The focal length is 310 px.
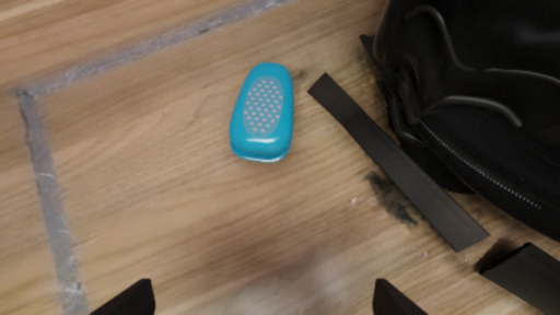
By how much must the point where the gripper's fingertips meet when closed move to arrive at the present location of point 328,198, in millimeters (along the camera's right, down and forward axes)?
(49, -12, 161)

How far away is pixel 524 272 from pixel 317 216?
0.16 m

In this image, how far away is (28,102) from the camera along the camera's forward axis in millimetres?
298

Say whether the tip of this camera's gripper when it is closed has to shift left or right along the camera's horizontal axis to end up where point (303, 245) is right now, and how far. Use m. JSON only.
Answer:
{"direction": "right", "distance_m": 0.026}

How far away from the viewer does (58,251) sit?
26.1cm

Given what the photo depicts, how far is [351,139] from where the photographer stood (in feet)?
0.94

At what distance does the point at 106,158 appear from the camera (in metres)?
0.28

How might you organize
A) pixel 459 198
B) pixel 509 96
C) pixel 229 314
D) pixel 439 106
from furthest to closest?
pixel 459 198, pixel 229 314, pixel 439 106, pixel 509 96

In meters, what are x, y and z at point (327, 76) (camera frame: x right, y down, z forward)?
(0.046, -0.078, 0.293)

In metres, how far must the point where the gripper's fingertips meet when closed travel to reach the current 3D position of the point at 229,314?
0.16

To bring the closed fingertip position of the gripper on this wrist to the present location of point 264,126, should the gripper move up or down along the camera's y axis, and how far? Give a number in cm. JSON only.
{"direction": "up", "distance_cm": 7.5}

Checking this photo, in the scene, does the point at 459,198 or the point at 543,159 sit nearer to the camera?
the point at 543,159

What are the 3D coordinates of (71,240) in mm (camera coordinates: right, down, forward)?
(-180, 71, 264)

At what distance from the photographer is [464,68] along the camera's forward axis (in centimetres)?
19.0

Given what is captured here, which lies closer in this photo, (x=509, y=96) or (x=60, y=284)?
(x=509, y=96)

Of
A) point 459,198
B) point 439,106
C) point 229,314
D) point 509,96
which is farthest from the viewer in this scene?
point 459,198

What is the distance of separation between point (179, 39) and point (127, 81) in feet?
0.22

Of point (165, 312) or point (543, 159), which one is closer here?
point (543, 159)

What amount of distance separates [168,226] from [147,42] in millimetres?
190

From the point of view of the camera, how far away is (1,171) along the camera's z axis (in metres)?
0.28

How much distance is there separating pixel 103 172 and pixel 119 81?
92 millimetres

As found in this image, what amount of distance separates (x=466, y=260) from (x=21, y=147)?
412 mm

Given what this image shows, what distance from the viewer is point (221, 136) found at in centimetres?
28.8

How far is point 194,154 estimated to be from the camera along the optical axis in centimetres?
28.4

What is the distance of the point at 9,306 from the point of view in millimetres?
250

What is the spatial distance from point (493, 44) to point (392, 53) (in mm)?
63

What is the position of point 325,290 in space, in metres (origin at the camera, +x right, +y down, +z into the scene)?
(0.038, 0.110, 0.253)
